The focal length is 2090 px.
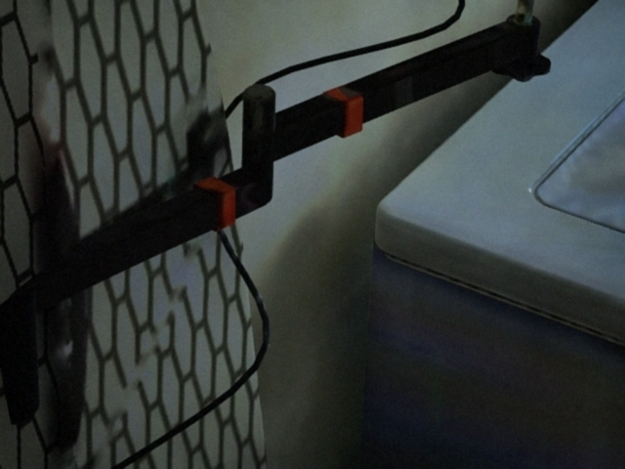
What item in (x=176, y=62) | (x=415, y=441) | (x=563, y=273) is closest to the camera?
(x=176, y=62)

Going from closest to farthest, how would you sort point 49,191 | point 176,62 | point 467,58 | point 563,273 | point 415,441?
point 49,191 < point 176,62 < point 467,58 < point 563,273 < point 415,441

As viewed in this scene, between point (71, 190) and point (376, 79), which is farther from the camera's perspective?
point (376, 79)

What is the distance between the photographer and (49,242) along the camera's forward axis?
3.921 ft

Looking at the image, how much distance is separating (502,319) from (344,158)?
0.19m

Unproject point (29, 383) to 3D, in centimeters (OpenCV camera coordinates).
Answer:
(-16.2, 8.6, 120.2)

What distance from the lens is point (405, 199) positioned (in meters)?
1.62

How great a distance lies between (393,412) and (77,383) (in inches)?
19.44

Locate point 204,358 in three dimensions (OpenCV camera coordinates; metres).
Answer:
(-0.071, 0.082, 1.383)

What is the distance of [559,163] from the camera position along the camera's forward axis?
1683mm

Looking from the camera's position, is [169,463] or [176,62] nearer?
[176,62]

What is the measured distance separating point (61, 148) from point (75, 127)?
1.6 cm

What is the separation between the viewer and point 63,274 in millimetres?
1199

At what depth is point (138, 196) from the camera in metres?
1.26

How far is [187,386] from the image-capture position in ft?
4.50

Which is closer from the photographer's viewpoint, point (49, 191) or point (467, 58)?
point (49, 191)

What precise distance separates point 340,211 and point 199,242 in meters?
0.36

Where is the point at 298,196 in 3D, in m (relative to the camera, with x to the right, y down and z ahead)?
(-0.011, -0.029, 1.613)

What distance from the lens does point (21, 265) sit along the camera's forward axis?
3.863 ft

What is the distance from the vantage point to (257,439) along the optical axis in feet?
4.85

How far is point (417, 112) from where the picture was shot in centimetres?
176.0

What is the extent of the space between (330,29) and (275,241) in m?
0.17

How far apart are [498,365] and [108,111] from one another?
513 mm
